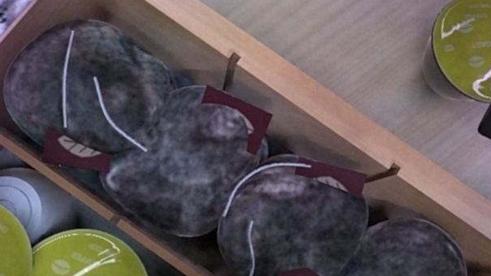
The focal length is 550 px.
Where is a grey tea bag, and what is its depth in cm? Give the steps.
Location: (65, 93)
Edge pixels: (35, 141), (134, 38)
Size in pixels = sqrt((134 - 35)**2 + (141 - 38)**2) = 143 px
True size ~ 5.5 cm
Depth = focal length * true size / size in pixels = 550 * 5.5 / 143 = 21.2 cm
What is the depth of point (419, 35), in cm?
29.0
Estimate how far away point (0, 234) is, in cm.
19.4
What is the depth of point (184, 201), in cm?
20.5
